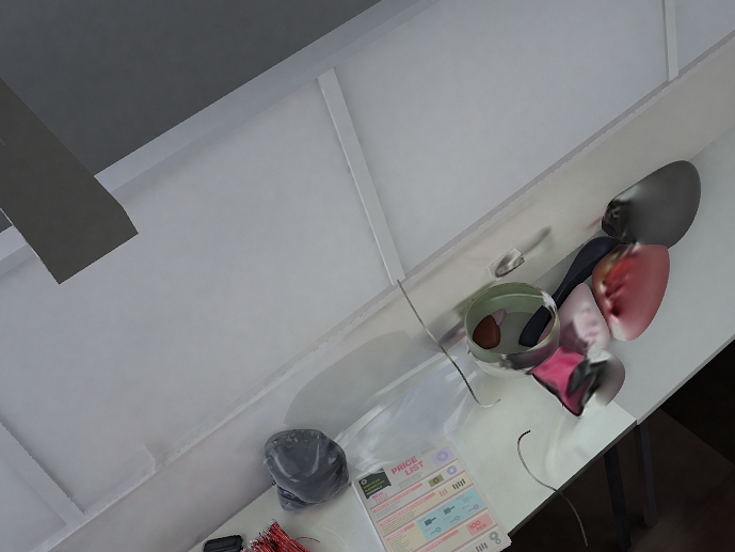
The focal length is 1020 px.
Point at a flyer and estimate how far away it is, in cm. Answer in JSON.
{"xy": [409, 508], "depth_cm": 274.1}
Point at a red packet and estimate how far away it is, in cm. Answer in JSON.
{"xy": [618, 295], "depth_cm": 306.4}
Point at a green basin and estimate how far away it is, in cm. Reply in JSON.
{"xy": [525, 362], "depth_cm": 291.2}
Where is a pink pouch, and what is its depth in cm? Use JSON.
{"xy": [575, 373], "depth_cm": 291.6}
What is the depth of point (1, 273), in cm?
200.6
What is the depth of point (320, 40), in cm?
232.3
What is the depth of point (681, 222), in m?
3.209
